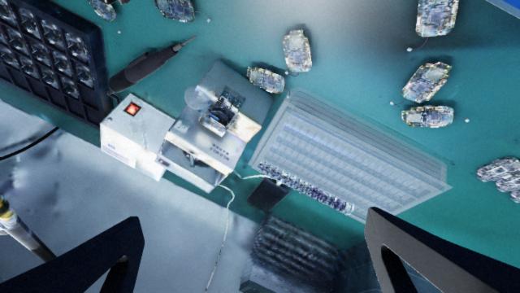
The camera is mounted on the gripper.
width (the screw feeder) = 12.3 cm
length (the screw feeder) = 22.7 cm
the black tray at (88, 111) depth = 74.6 cm
